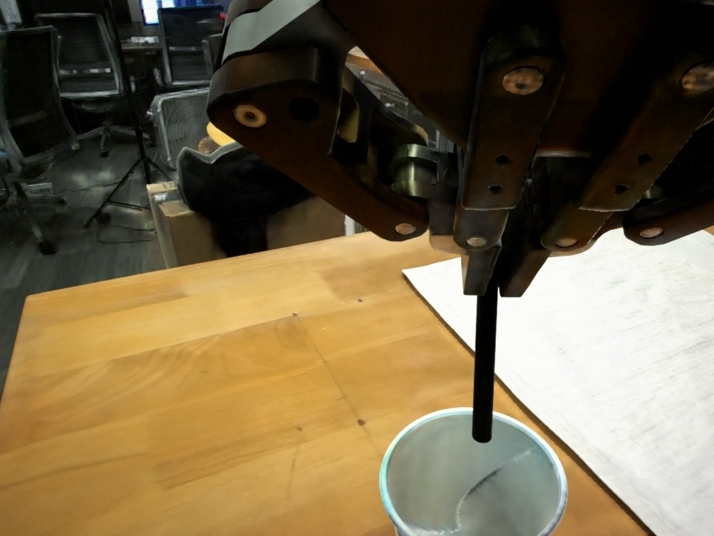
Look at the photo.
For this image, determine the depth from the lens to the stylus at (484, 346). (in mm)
approx. 175 mm
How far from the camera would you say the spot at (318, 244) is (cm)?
approx. 62.5 cm
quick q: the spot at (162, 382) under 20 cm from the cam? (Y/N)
N
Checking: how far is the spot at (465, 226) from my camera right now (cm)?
approx. 12.0 cm
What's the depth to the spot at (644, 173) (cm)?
approx. 9.1 cm
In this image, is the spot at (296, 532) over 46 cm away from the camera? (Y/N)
N
